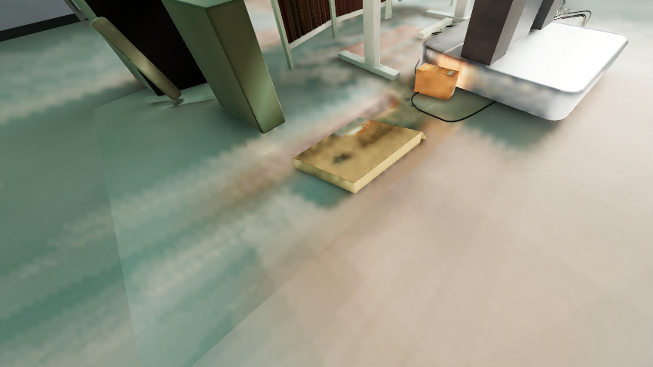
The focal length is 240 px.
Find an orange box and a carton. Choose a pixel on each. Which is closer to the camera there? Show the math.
Orange box: at (427, 84), depth ≈ 115.9 cm
Carton: at (375, 142), depth ≈ 91.4 cm
Comparison: 91.4 < 115.9
Closer: carton
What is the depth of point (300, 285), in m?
0.647
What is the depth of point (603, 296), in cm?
57.0
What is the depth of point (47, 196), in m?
0.962
